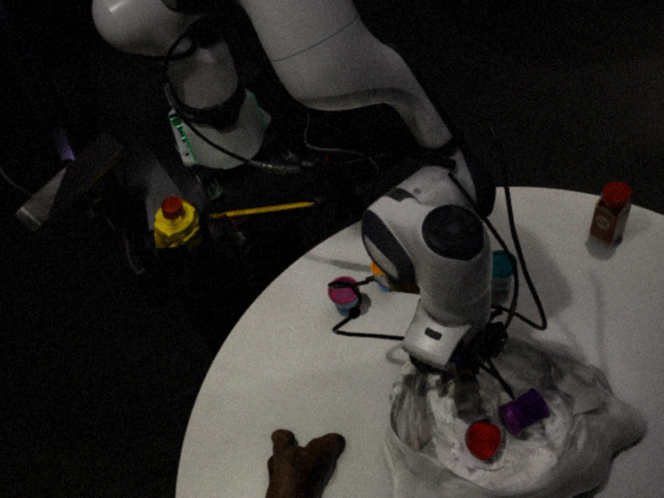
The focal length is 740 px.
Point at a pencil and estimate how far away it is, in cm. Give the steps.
Pixel: (304, 203)
Edge pixels: (209, 216), (315, 203)
Size in pixels = sqrt((315 - 209)^2 + (216 - 203)^2) = 107 px
Real size: about 19.4 cm
Distance from the camera = focal length * real size / size in pixels = 740 * 19.4 / 107 = 134.2 cm
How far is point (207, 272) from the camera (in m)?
1.284
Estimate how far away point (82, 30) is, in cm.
168.3
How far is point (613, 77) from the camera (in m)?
2.462
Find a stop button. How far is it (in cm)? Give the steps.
Pixel: (169, 228)
Edge pixels: (154, 233), (199, 227)
Size in pixels = sqrt((199 - 154)^2 + (233 - 227)^2) = 45 px
Real size: about 8.1 cm
Distance from the camera = focal length * real size / size in pixels = 740 * 8.1 / 45 = 133.2 cm
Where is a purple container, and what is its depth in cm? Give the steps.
Pixel: (532, 411)
Edge pixels: (516, 417), (544, 400)
Size in pixels = sqrt((544 - 516)^2 + (417 - 400)^2) = 33 px
Real size: about 4.6 cm
Distance from the camera = focal length * real size / size in pixels = 740 * 4.6 / 33 = 103.2 cm
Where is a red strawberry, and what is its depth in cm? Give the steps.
Pixel: (479, 446)
Edge pixels: (469, 452), (496, 425)
Size in pixels = sqrt((496 - 469)^2 + (452 - 425)^2) = 38 px
Real size: about 5.3 cm
Distance from the camera = focal length * real size / size in pixels = 740 * 5.3 / 38 = 103.2 cm
